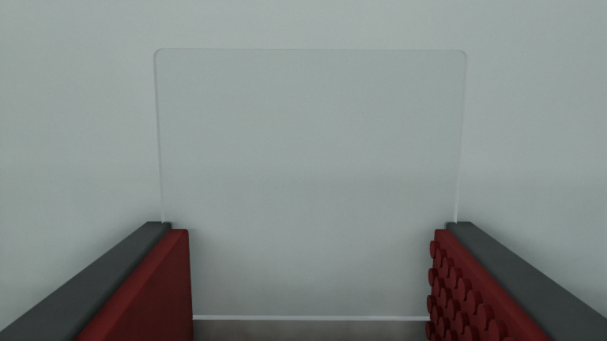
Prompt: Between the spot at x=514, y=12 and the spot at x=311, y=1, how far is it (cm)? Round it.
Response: 3

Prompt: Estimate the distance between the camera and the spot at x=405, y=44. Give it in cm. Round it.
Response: 8

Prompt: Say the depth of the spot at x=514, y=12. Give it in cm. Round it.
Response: 8

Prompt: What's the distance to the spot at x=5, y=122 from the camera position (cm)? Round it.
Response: 8

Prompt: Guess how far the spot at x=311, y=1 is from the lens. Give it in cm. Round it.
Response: 8

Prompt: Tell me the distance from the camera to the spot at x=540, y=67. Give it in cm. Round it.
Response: 8

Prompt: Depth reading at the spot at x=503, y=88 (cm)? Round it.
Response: 8

